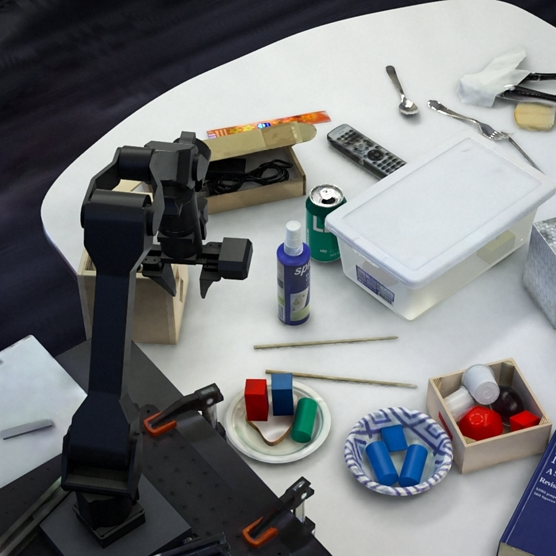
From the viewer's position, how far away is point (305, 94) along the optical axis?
8.416 ft

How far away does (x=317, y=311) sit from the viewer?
7.152 ft

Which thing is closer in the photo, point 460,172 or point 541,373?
point 541,373

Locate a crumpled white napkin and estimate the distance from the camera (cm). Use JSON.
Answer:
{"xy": [469, 90], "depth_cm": 253.4}

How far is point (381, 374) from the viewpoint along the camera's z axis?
6.846 feet

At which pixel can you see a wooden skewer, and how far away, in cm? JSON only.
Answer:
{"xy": [254, 346], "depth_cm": 212.2}

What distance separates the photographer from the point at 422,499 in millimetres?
1927

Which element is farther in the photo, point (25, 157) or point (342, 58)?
point (25, 157)

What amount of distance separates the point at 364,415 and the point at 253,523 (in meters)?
0.38

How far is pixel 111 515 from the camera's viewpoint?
163.5 centimetres

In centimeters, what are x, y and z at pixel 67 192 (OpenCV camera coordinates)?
(-35.8, -14.5, 238.2)

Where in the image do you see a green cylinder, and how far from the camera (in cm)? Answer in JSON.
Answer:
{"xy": [304, 429], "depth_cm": 197.4}

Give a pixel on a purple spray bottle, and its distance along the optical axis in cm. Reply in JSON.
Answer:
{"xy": [287, 297], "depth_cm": 211.2}

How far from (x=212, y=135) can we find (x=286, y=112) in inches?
5.82

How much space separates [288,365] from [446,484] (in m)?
0.31

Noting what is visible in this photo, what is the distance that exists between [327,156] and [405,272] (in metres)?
0.44

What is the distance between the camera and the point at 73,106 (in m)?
3.76

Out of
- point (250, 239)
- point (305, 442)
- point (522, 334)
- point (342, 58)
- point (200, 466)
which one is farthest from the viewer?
point (342, 58)

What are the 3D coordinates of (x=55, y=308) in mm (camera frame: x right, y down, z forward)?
(-512, 71, 3227)

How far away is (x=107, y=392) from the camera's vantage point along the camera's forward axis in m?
1.59

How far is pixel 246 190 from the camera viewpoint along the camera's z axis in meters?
2.32
